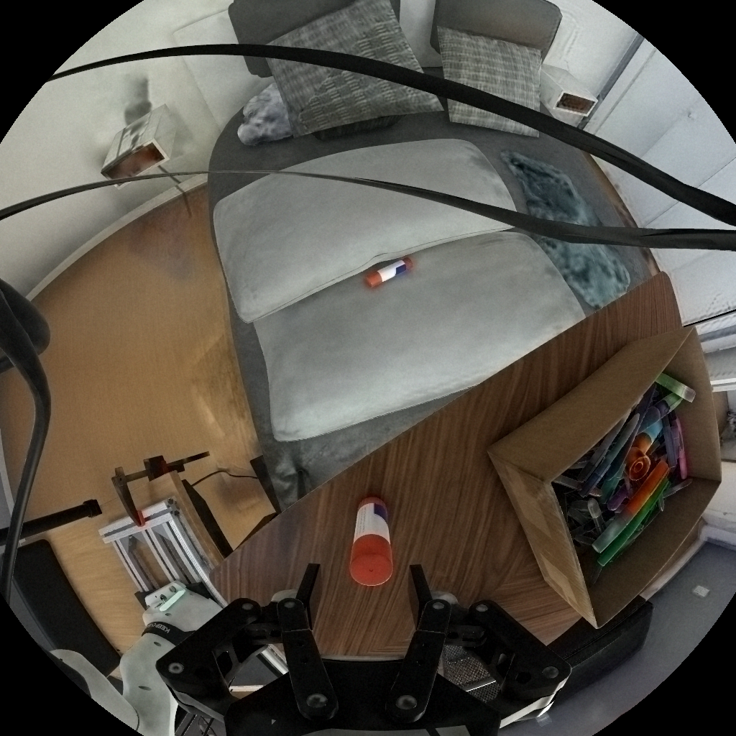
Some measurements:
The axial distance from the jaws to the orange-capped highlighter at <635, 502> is 3.2 cm.
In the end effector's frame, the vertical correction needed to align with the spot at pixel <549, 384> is 11.5 cm up.
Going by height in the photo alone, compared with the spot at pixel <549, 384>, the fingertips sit lower.
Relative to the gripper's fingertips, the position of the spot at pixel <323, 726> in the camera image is lower.
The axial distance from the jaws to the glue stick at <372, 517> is 6.2 cm.
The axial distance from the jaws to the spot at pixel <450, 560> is 10.9 cm.
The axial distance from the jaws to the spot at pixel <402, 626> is 11.0 cm.
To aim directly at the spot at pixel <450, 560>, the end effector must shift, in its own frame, down.
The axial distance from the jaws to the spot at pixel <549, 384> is 10.8 cm.
